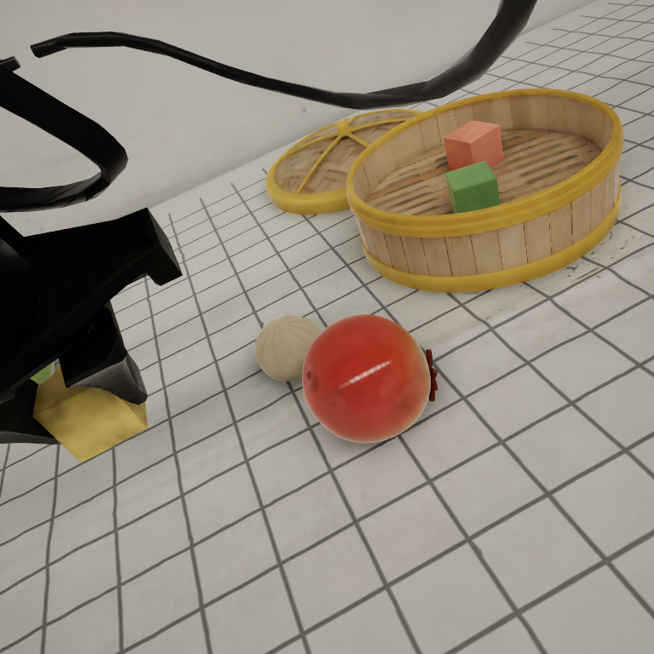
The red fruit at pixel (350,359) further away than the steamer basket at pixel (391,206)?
nope
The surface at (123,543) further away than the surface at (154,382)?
nope
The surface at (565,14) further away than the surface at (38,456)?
yep
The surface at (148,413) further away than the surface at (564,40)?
nope
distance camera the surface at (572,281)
38.0 cm
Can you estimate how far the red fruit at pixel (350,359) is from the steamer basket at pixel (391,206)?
24.1 cm
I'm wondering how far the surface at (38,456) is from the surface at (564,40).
80.8 cm
